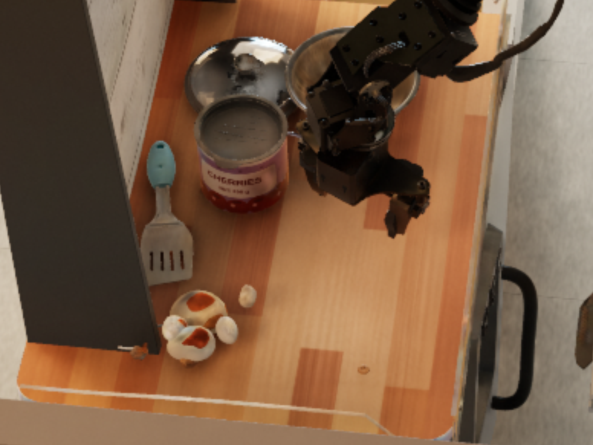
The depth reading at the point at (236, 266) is 5.7 feet.
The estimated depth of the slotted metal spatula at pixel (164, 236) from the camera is 5.7 feet.
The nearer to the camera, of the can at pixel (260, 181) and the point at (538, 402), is the can at pixel (260, 181).
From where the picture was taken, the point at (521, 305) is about 7.7 feet away.
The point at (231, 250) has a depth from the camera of 5.7 feet.
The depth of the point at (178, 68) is 6.1 feet.
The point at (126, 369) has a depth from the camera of 5.5 feet.
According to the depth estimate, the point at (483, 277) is 6.1 feet from the camera.
